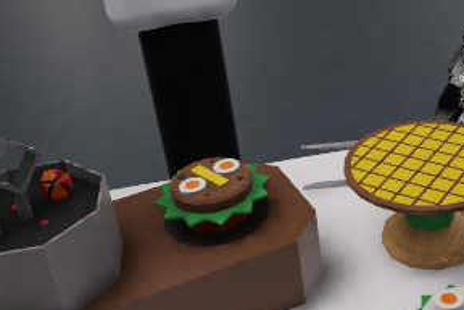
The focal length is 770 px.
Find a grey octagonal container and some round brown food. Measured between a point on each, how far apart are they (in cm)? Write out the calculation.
Grey octagonal container: at (13, 284), depth ≈ 59.4 cm
Round brown food: at (223, 178), depth ≈ 69.8 cm
Offset in the image plane ≈ 16.8 cm
Depth offset = 69.8 − 59.4 = 10.4 cm
Total distance = √(offset in the image plane² + depth offset²) = √(16.8² + 10.4²) = 19.8 cm
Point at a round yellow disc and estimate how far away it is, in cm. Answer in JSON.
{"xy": [429, 183], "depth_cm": 70.2}
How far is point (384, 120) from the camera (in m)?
2.485
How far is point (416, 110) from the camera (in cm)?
252.0
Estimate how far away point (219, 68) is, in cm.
124.6
